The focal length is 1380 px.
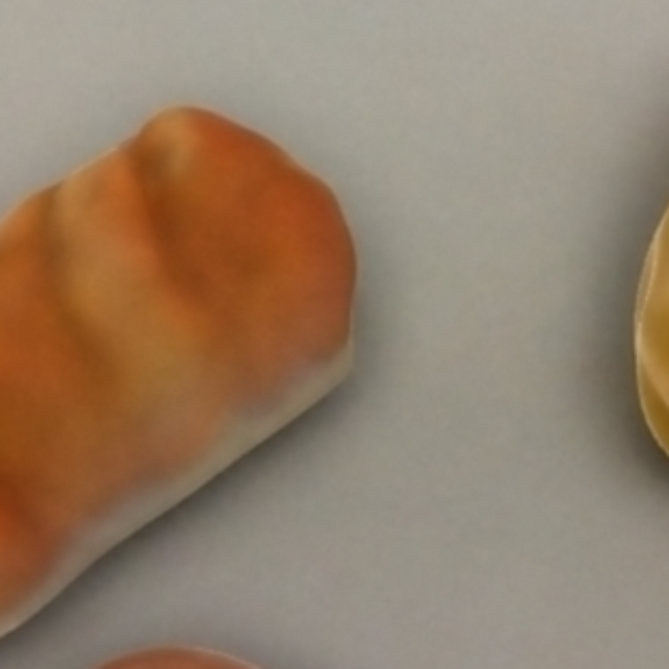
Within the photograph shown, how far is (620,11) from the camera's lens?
0.924 feet

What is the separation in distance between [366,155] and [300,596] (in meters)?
0.09

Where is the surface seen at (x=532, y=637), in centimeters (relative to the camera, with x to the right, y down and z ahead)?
(3.1, 4.8, 22.4)

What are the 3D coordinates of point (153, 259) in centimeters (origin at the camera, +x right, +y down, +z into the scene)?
(-2.9, -1.2, 21.7)

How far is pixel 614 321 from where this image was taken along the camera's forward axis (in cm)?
24.9

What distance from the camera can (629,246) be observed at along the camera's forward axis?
256 mm

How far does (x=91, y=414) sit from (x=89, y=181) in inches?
1.59

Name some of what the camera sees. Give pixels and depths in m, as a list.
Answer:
- orange brown bread roll [168,265]: 0.218 m

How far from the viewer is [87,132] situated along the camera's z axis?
0.901ft

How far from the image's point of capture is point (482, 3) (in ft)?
0.93

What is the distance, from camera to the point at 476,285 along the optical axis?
0.25m

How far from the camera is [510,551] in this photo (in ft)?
0.76

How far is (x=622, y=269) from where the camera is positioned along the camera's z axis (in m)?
0.25
